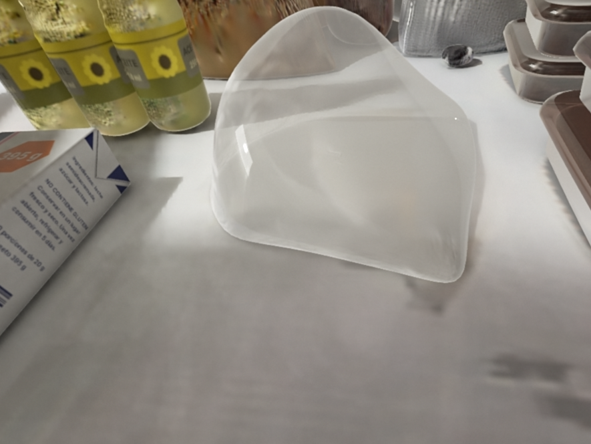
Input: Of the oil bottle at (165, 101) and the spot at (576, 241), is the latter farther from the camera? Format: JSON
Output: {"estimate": false}
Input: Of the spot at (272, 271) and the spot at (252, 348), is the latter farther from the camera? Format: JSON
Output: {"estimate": false}
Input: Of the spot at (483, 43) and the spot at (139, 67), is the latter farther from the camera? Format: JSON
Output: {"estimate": false}
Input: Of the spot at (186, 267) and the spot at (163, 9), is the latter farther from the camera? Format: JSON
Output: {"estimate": true}
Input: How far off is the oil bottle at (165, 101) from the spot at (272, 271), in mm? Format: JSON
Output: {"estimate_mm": 158}
